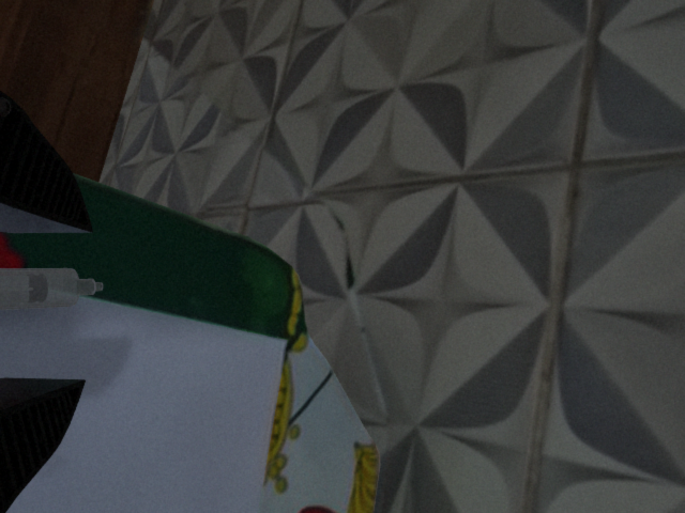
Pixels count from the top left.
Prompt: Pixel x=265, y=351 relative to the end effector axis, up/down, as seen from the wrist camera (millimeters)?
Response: down: 29

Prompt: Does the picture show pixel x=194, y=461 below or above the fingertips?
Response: below

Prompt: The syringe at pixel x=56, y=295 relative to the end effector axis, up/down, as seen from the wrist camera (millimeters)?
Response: up: 3

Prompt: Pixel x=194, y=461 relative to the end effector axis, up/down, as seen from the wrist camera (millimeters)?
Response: down: 83

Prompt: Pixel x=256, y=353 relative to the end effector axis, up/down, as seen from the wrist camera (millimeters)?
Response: down: 30

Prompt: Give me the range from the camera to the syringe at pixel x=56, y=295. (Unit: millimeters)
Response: 266

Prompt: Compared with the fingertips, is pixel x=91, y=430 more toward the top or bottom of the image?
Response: bottom

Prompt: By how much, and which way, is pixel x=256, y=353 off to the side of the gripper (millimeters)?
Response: right: 14

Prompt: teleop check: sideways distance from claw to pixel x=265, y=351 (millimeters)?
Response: right: 18

